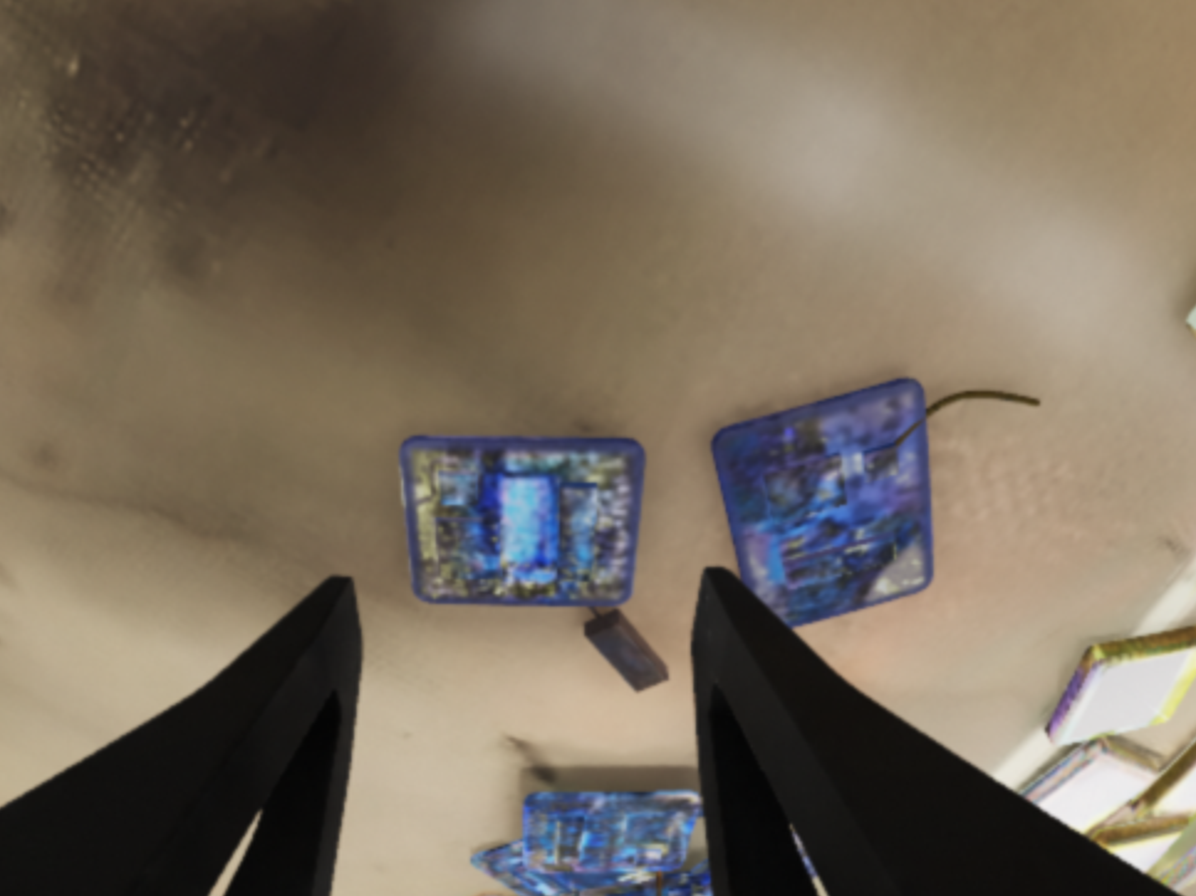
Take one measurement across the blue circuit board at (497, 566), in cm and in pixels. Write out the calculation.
Physical size: about 3.3 cm
Edges: (411, 575), (636, 553)
Size in pixels = sqrt((636 - 411)^2 + (575 - 553)^2) = 226 px
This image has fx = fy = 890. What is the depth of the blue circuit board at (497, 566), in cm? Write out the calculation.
Distance = focal length * physical size / size in pixels = 890 * 3.3 / 226 = 13.0 cm
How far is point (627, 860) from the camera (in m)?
0.156
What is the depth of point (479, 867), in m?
0.165
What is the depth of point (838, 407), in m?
0.111
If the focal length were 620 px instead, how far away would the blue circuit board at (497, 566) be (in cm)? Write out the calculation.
Distance = focal length * physical size / size in pixels = 620 * 3.3 / 226 = 9.1 cm
